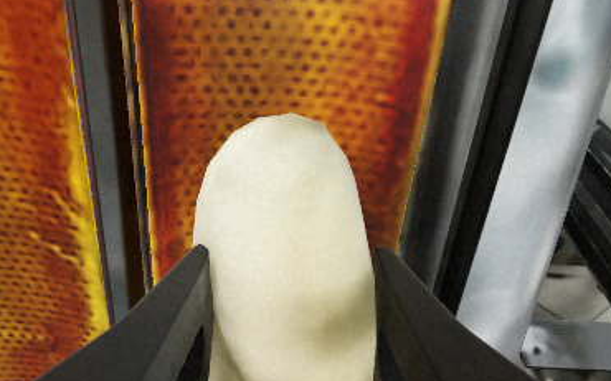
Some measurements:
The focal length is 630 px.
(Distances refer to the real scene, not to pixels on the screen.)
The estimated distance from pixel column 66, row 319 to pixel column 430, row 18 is 182 mm.
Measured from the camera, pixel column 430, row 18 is 175 mm away.
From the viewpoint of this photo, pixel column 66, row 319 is 255 mm away.
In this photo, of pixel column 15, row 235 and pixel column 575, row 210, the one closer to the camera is pixel column 15, row 235.
